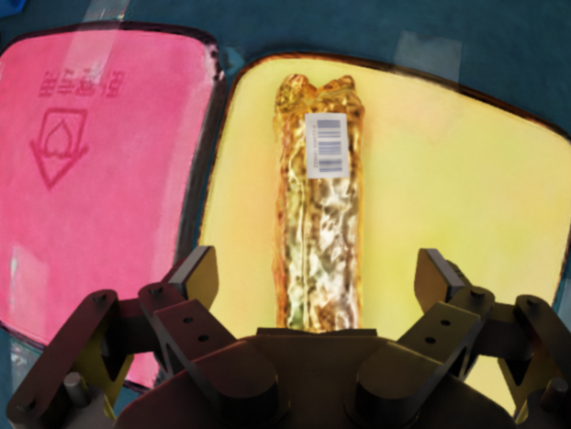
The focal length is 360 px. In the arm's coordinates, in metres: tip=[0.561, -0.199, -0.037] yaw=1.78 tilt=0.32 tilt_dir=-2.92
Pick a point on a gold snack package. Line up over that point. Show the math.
Gold snack package: pixel (313, 119)
Going straight down, the gripper lands at: (317, 253)
Error right in the image: about -0.003 m
Error up in the image: about 0.078 m
Image right, in the arm's axes = (cos(yaw), sin(yaw)) = (cos(1.78), sin(1.78)) = (-0.208, 0.978)
Image up, in the arm's axes = (-sin(yaw), cos(yaw)) = (-0.978, -0.208)
Move = error right * image right + error up * image up = -0.003 * (-0.208, 0.978) + 0.078 * (-0.978, -0.208) = (-0.076, -0.019) m
New position = tip + move = (0.561, -0.199) + (-0.076, -0.019) = (0.485, -0.218) m
Length of the move = sqrt((-0.076)^2 + (-0.019)^2) = 0.078 m
Already lined up (within 0.02 m)? 0.078 >= 0.02, so no
